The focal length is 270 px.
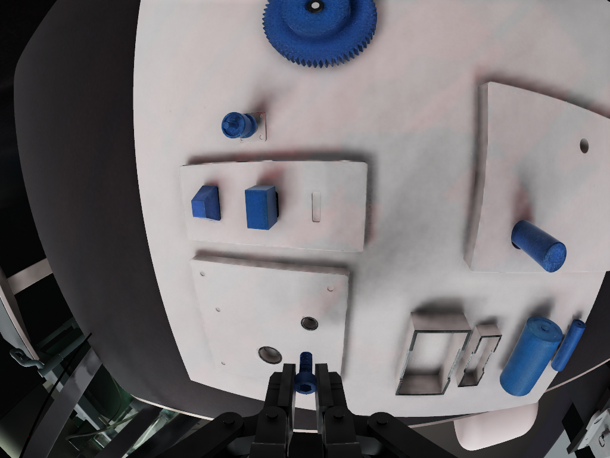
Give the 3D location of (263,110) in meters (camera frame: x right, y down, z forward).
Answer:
(-0.024, -0.069, 0.143)

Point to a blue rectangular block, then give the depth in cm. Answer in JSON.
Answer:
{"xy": [261, 209], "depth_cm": 13.7}

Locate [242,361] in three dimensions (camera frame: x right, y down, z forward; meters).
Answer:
(-0.052, 0.109, 0.200)

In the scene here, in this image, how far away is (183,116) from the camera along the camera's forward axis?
15.4 cm

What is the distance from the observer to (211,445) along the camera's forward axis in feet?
0.246

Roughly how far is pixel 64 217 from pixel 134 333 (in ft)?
0.534

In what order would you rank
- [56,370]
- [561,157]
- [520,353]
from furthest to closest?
1. [56,370]
2. [520,353]
3. [561,157]

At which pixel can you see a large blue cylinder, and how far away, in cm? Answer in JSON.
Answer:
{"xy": [526, 370], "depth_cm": 12.8}

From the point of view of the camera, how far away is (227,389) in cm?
23.4

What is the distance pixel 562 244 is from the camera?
0.273ft

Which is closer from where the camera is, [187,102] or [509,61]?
[509,61]

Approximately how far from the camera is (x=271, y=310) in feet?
0.576

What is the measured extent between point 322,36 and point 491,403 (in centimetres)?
32.3

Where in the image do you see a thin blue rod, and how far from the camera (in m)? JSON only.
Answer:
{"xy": [580, 326], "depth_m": 0.125}

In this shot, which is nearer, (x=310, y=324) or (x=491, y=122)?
(x=491, y=122)

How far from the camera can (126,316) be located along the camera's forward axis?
0.808ft

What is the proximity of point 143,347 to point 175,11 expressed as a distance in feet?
1.106

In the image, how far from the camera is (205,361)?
0.225 m

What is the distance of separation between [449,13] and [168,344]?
36.2 centimetres

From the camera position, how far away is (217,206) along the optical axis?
158mm

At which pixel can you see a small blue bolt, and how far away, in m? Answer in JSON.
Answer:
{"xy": [307, 383], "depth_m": 0.131}
